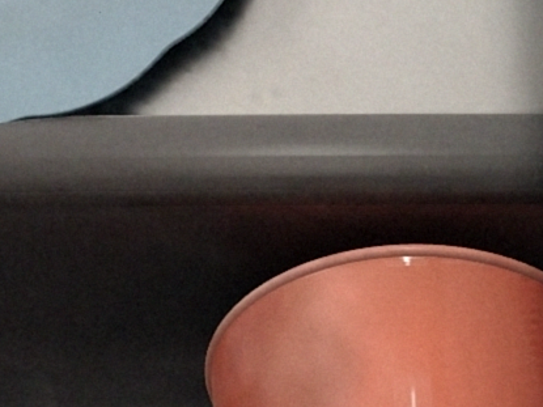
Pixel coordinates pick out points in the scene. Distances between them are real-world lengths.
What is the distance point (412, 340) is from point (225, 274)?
3.5 centimetres

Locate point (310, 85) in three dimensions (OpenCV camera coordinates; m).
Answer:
(0.005, -0.015, 0.128)

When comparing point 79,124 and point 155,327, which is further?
point 155,327

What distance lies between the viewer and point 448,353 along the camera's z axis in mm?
110

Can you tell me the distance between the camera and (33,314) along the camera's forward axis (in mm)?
150

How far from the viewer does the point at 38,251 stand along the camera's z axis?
133 millimetres

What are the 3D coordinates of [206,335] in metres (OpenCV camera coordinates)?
(-0.010, 0.021, 0.155)

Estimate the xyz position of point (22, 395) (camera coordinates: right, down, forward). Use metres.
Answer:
(-0.045, 0.035, 0.175)

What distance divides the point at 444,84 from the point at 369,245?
2.3 centimetres

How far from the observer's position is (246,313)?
127 mm

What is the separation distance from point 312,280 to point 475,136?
2.7cm

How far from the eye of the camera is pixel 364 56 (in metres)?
0.129

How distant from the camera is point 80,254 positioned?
0.436 feet

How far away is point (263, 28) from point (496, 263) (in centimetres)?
4.4

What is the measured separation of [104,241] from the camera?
0.426 ft

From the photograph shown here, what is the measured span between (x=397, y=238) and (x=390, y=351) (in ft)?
0.069

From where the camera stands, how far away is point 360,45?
0.130m

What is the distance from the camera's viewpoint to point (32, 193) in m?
0.120

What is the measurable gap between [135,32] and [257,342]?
1.67 inches
